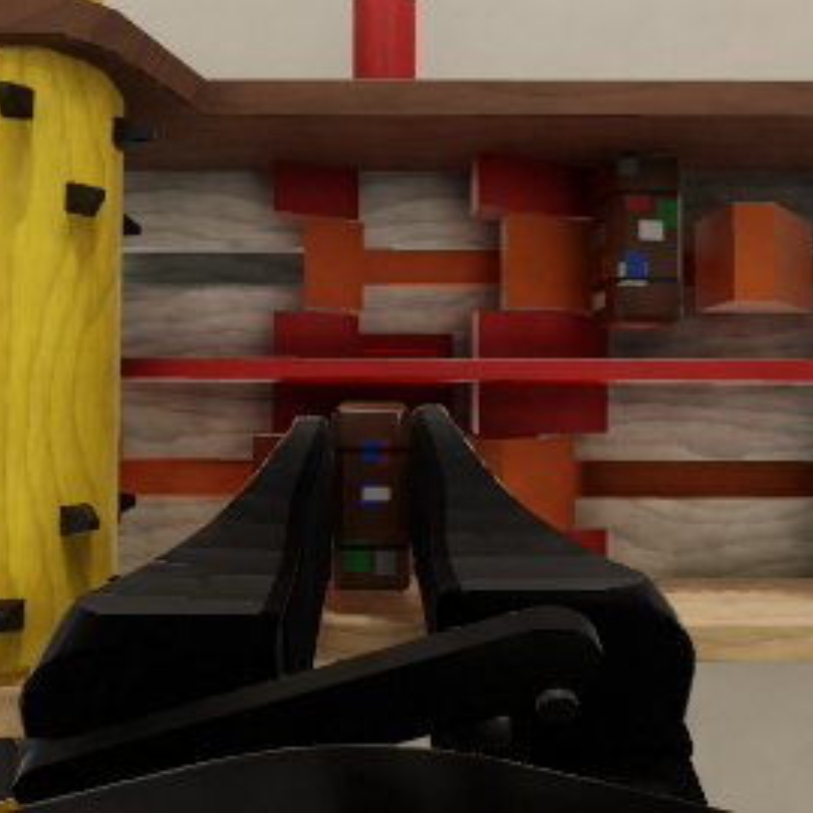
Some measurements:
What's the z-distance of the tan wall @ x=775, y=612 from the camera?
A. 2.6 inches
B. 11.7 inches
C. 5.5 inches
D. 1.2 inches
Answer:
C. 5.5 inches
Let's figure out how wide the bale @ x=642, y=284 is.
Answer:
0.7 inches
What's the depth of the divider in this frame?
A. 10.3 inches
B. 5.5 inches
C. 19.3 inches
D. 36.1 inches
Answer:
B. 5.5 inches
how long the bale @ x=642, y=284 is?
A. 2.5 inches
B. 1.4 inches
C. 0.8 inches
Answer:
B. 1.4 inches
